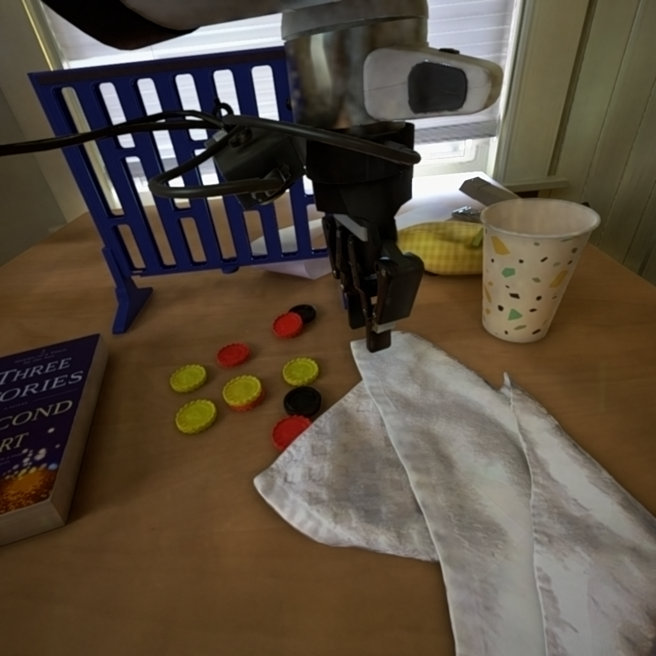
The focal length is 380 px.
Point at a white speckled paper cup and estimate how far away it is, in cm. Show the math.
Location: (525, 291)
Edge pixels: (540, 198), (542, 336)
Size in the image = sqrt((542 - 540)^2 + (336 - 198)^2) = 138 px
Physical size ≈ 12.6 cm
Depth = focal length * physical size / size in the image = 380 * 12.6 / 138 = 34.7 cm
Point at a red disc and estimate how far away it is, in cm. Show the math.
Location: (227, 355)
Edge pixels: (217, 359), (249, 351)
Size in the image = sqrt((249 - 217)^2 + (359 - 351)^2) = 33 px
Physical size ≈ 3.1 cm
Depth = focal length * physical size / size in the image = 380 * 3.1 / 33 = 35.7 cm
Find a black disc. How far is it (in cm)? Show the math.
Location: (299, 399)
Edge pixels: (283, 402), (322, 402)
Size in the image = 322 - 283 = 39 px
Physical size ≈ 3.2 cm
Depth = focal length * physical size / size in the image = 380 * 3.2 / 39 = 31.2 cm
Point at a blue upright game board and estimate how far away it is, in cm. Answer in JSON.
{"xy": [139, 224], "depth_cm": 40.1}
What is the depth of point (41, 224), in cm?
92.8
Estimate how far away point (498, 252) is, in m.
0.313
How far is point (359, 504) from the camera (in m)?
0.238
